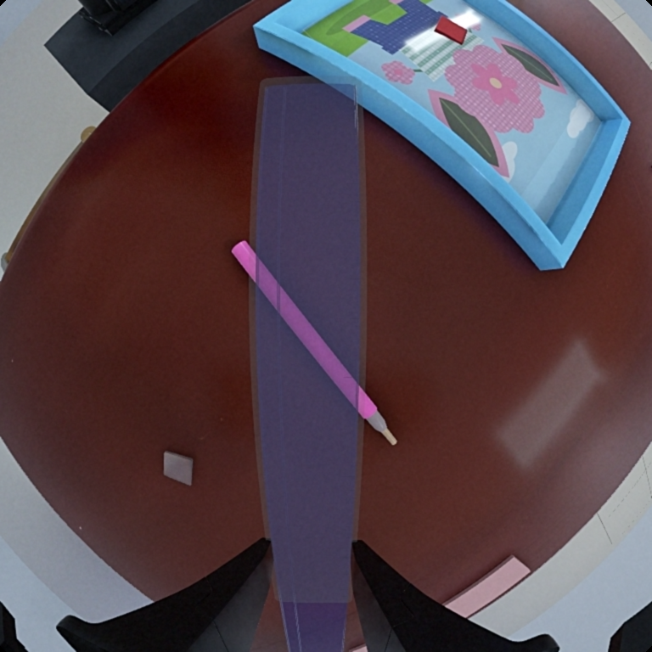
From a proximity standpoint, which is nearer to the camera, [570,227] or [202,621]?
[202,621]

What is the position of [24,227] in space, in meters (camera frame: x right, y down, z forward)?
(-0.698, -0.229, 0.462)

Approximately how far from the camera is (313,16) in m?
0.106

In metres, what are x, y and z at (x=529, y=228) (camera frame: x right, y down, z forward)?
(0.086, -0.041, 0.110)

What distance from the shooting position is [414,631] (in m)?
0.040

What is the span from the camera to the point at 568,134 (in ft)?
0.384

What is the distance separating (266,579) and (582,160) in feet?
0.789

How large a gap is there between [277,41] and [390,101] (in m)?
0.066

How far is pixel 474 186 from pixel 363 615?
0.538 feet

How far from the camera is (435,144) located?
11.2cm

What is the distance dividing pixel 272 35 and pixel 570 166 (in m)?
0.167

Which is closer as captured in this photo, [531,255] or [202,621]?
[202,621]

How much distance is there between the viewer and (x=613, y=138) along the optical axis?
0.103 metres

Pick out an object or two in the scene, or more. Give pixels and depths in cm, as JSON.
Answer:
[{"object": "red square block", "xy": [444, 26], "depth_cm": 10.9}, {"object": "pink pen", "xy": [379, 424], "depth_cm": 12.8}, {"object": "clear purple ruler", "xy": [291, 302], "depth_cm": 8.4}, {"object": "small gray square", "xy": [182, 472], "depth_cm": 13.6}, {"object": "pink card", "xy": [512, 571], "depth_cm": 14.2}]

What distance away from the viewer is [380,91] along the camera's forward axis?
0.339 feet

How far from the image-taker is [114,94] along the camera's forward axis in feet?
0.452

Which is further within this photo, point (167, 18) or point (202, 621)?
point (167, 18)

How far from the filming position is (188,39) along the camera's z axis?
0.141m
